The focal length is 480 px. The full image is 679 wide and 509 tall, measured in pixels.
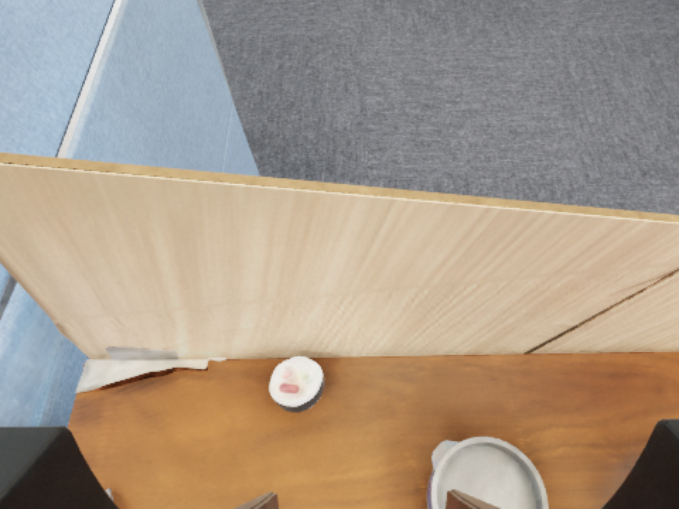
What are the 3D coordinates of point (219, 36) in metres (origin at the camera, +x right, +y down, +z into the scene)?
(-0.395, -0.727, 1.612)

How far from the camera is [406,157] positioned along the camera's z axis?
1335 millimetres

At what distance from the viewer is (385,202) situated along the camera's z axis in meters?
0.176

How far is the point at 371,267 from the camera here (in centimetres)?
22.2

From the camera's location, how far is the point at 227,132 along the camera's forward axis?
863 millimetres

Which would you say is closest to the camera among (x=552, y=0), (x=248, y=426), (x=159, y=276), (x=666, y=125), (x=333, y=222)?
(x=333, y=222)

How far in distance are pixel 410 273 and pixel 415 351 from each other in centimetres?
12.7

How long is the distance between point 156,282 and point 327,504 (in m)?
0.177

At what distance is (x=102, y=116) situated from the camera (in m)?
0.468

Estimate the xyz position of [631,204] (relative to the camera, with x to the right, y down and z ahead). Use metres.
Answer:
(0.784, -0.135, 1.230)

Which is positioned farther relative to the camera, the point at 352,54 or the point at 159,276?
the point at 352,54

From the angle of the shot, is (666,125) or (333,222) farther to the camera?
(666,125)

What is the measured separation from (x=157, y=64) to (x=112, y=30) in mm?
94

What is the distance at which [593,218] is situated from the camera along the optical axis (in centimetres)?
18.3

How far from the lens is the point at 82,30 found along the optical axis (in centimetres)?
47.3

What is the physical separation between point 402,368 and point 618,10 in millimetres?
1841

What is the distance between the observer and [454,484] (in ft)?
0.923
